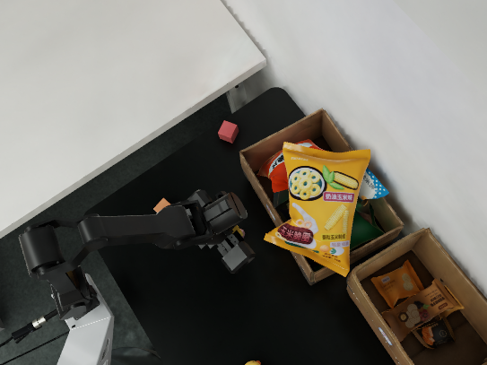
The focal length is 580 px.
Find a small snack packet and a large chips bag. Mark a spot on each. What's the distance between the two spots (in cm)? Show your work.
Small snack packet: pixel (404, 281), depth ~ 121.1 cm
Large chips bag: pixel (317, 225), depth ~ 109.3 cm
Offset in the image plane ~ 23.6 cm
Depth offset = 121.1 - 109.3 = 11.8 cm
Straight-line distance = sqrt(offset in the image plane**2 + depth offset**2) = sqrt(23.6**2 + 11.8**2) = 26.4 cm
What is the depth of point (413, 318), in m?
1.16
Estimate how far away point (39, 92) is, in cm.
146.5
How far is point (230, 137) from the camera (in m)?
1.38
